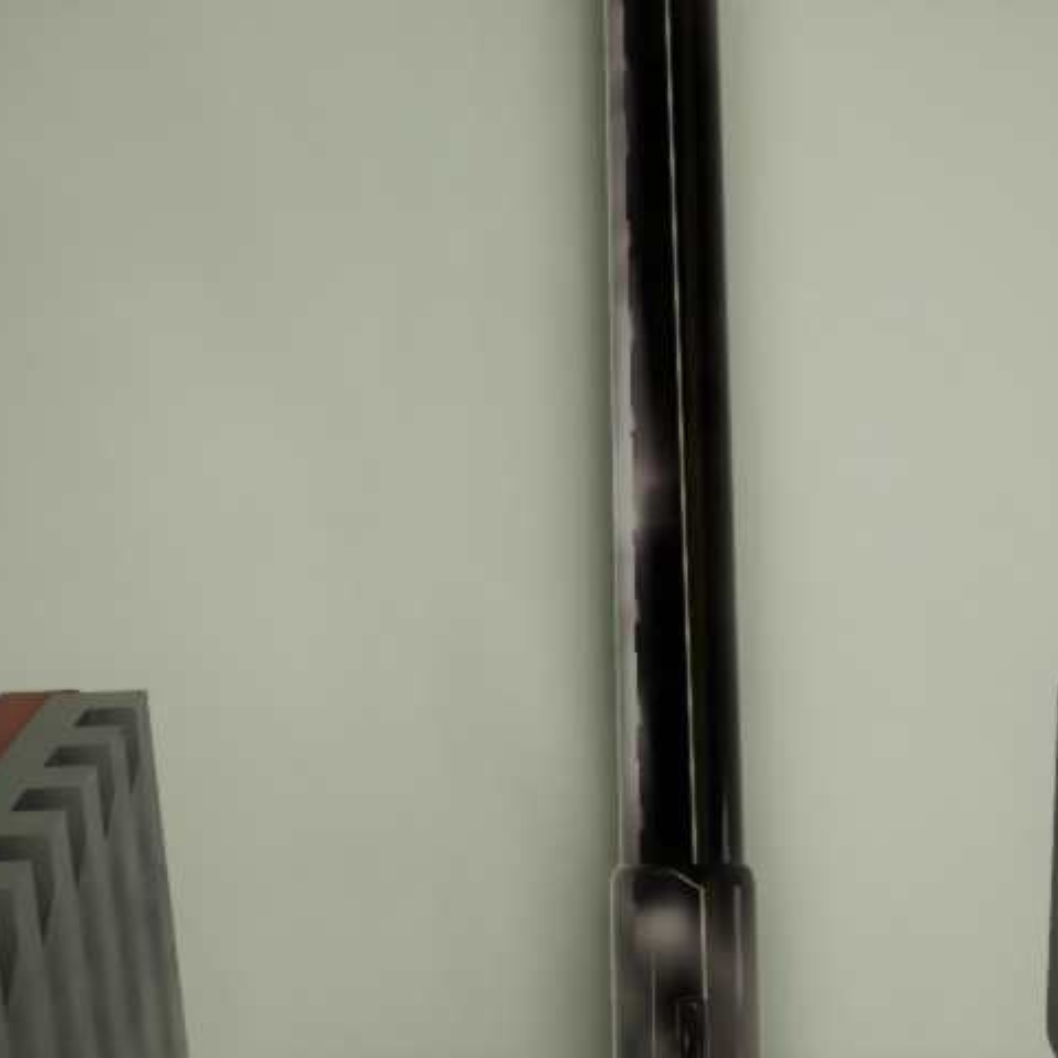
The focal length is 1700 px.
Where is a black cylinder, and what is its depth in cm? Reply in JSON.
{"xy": [671, 900], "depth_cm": 14.2}
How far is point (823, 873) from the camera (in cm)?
15.5
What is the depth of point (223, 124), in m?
0.17
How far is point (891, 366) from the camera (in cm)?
16.3
